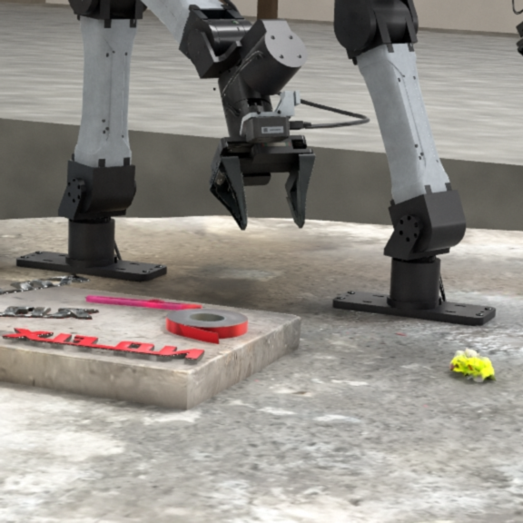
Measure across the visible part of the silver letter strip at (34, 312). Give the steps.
Actual span ≈ 9.5 cm
Edge pixels: (3, 311), (89, 314)
Span in the image = √((89 − 3)² + (314 − 311)²) = 86 px
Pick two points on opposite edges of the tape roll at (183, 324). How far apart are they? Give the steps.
Actual span ≈ 8.9 cm
Edge pixels: (166, 326), (247, 326)
Span in the image = 247 − 166 = 81 px
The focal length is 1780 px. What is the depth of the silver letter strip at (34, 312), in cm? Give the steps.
Distance = focal length × actual span ÷ span in the image = 1780 × 9.5 ÷ 86 = 196.6 cm
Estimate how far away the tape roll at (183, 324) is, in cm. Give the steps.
Distance = focal length × actual span ÷ span in the image = 1780 × 8.9 ÷ 81 = 195.6 cm
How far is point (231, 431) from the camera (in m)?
1.716
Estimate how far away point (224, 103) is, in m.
2.041
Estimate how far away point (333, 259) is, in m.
2.549
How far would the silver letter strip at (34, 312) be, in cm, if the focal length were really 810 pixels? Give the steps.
Distance = focal length × actual span ÷ span in the image = 810 × 9.5 ÷ 86 = 89.5 cm
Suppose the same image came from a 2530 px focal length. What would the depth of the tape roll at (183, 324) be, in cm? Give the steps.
Distance = focal length × actual span ÷ span in the image = 2530 × 8.9 ÷ 81 = 278.0 cm
